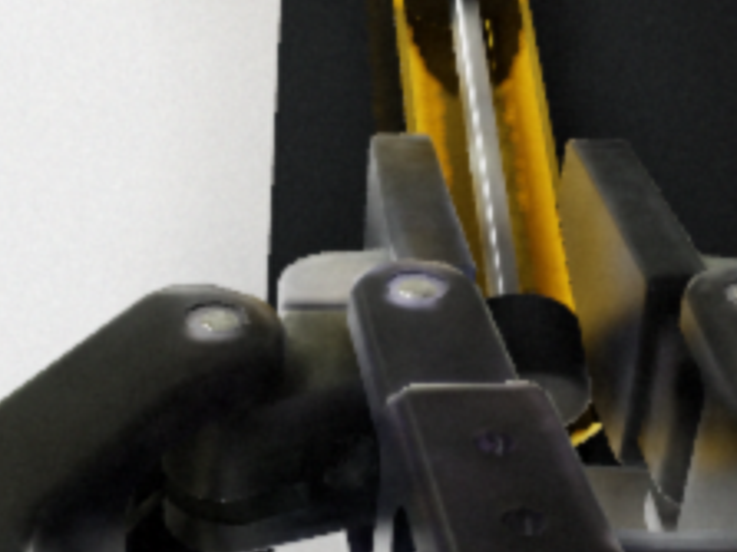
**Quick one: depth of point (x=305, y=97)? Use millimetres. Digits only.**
200

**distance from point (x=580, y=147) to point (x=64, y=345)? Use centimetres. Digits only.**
6.8

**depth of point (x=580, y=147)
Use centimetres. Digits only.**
16.8

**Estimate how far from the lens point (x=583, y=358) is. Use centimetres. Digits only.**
15.6

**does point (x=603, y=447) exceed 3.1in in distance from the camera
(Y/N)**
Y

